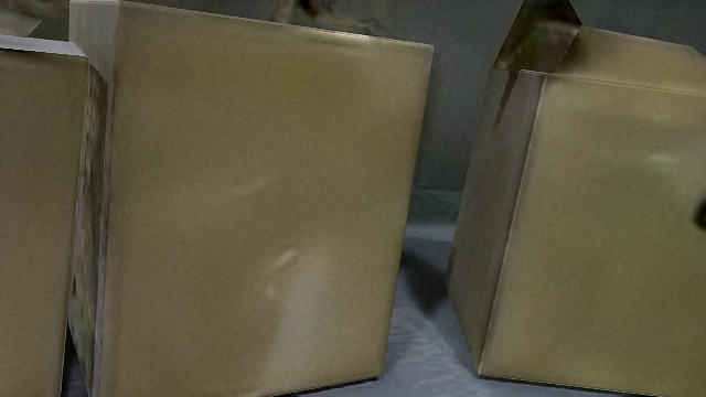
From the lens, the spot at 468,258 is about 27.1 cm away.
Relative to the camera, the spot at 200,329 sits at a depth of 17.8 cm.
The spot at 311,65 is at a depth of 17.2 cm.
Ranking the spot at 186,161 and the spot at 485,193 by depth, the farther comes out as the spot at 485,193.
